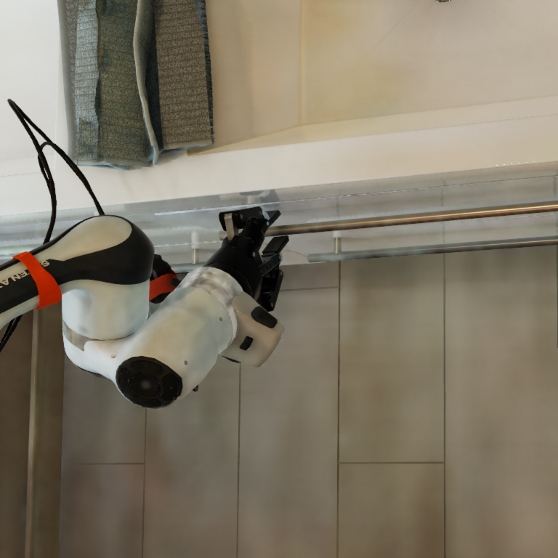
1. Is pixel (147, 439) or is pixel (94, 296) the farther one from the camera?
pixel (147, 439)
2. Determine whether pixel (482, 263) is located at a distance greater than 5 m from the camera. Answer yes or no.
no
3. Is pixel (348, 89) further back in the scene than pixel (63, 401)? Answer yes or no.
no
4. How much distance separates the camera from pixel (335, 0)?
2.00 m
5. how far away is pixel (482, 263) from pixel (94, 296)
1.11 m
